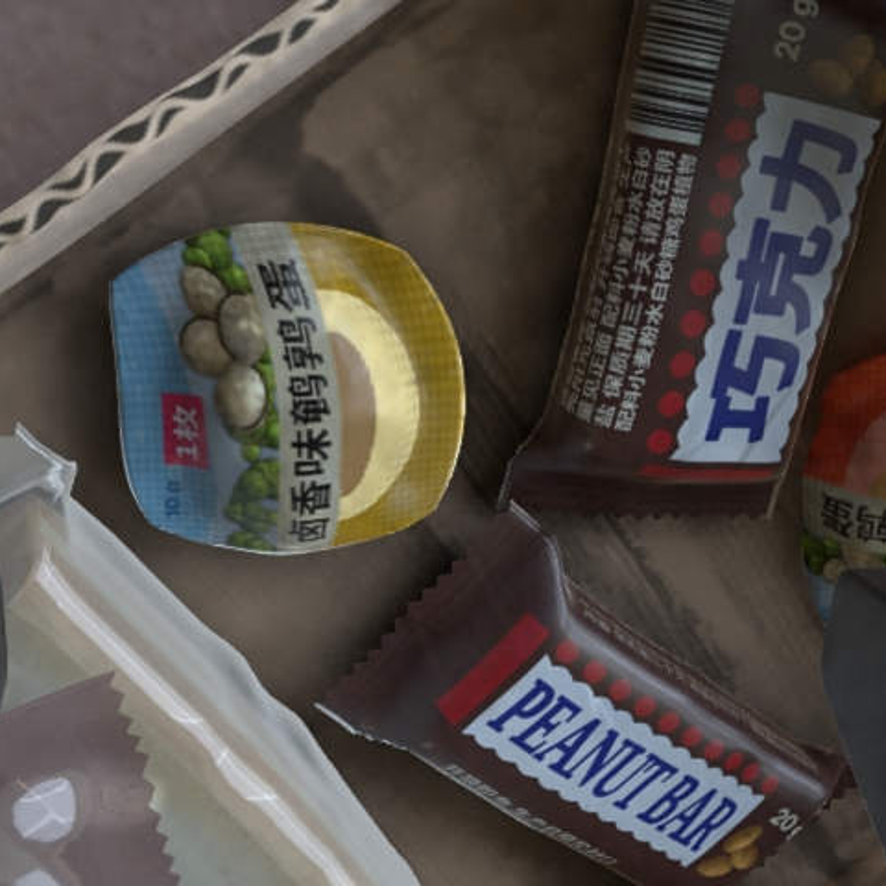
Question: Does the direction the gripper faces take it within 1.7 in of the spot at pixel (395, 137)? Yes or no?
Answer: yes

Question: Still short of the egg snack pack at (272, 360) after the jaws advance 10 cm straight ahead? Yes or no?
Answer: no

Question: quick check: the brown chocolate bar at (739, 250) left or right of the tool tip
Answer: right

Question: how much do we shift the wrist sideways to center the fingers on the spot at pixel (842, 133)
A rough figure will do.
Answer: 5 cm to the right

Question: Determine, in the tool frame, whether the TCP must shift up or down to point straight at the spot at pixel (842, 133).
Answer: up

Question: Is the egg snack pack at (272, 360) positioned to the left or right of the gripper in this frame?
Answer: left

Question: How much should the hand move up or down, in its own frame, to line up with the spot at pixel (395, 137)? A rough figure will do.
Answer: 3 cm up

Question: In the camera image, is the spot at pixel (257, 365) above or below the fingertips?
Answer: above

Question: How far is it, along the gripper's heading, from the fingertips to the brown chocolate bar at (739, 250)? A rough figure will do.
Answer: approximately 6 cm

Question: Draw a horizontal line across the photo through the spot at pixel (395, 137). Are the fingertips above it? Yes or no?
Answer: no

